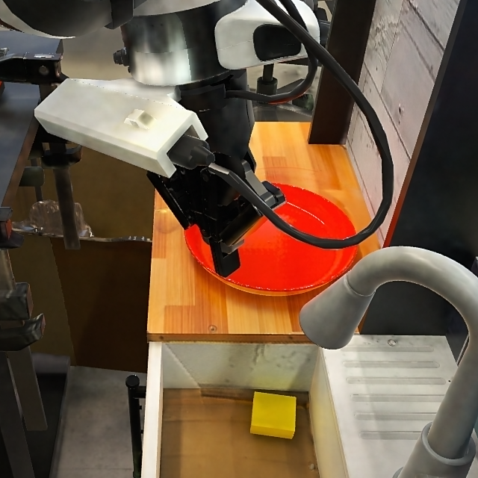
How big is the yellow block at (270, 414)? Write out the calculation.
Real size ≈ 4.1 cm
Edge pixels: (251, 412), (295, 418)
Size in the image = √((295 - 251)² + (418 - 412)²) = 44 px
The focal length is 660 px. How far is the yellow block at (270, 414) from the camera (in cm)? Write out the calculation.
Distance = focal length · real size / size in the image = 660 · 4.1 / 44 = 61.5 cm
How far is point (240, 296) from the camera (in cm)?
65.3
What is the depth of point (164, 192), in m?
0.537
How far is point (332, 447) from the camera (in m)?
0.565
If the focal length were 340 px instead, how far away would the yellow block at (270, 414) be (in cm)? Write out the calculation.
Distance = focal length · real size / size in the image = 340 · 4.1 / 44 = 31.7 cm
